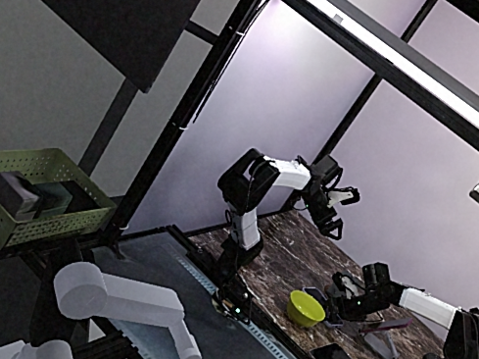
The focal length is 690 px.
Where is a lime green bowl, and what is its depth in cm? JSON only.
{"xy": [306, 308], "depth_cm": 194.6}
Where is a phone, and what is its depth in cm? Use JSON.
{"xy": [402, 323], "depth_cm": 197.3}
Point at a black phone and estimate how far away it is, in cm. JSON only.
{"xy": [339, 358], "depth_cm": 183.9}
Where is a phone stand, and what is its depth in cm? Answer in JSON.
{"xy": [384, 351], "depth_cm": 202.0}
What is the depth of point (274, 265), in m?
2.10
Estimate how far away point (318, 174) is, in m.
1.82
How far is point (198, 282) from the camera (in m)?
1.77
